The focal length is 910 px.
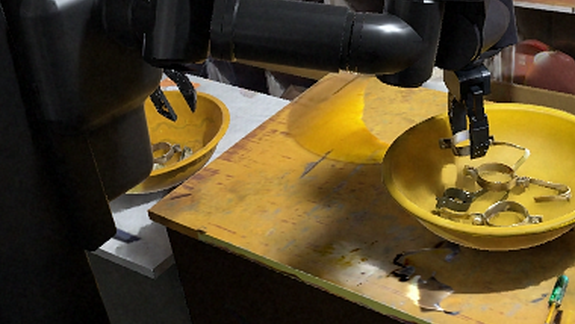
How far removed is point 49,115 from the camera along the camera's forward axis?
1.218m

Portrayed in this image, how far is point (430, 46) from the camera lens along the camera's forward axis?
3.858 feet

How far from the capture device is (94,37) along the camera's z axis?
1.214 meters

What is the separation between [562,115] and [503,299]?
0.389 m

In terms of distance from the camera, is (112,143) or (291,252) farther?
(291,252)

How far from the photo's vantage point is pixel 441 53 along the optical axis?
1.237 m

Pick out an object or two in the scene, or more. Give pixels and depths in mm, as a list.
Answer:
- green screwdriver (562, 288): 1410 mm
- metal pipe clamp (457, 194): 1636 mm

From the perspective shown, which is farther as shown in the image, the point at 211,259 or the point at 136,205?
the point at 136,205

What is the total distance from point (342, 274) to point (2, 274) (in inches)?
22.57

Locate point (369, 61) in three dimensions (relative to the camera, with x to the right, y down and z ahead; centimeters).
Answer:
(10.2, -12.5, 114.4)

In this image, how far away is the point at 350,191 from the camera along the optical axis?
5.724 feet

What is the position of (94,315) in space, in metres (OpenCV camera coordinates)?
(-0.301, 0.240, 1.406)

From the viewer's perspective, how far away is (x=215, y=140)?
1989 millimetres

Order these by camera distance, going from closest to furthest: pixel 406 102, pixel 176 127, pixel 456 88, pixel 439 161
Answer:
pixel 456 88
pixel 439 161
pixel 406 102
pixel 176 127

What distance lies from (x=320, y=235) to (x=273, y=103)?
752 millimetres

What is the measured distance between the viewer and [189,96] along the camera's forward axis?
2.006m

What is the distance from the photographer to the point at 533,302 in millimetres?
1419

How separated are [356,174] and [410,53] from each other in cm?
65.1
